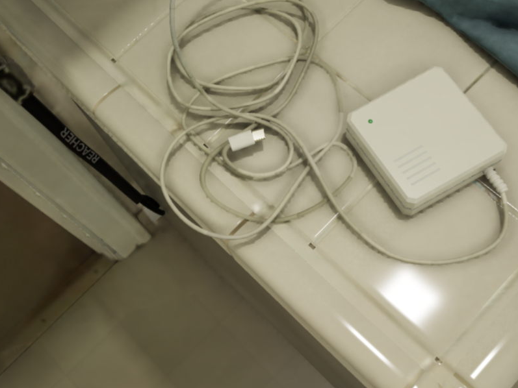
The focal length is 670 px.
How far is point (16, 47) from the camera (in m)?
0.827
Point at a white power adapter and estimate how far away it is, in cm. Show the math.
Pixel: (408, 150)
Opposite edges: (382, 186), (480, 113)
Span in pixels = √((480 - 382)² + (186 - 113)²) = 122 px
True span ≈ 8.2 cm
Distance from the camera = focal length × true span / span in pixels = 670 × 8.2 / 122 = 45.0 cm
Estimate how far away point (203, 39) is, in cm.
54.0
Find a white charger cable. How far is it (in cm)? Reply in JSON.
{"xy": [238, 141], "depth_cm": 48.3}
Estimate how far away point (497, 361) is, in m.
0.423
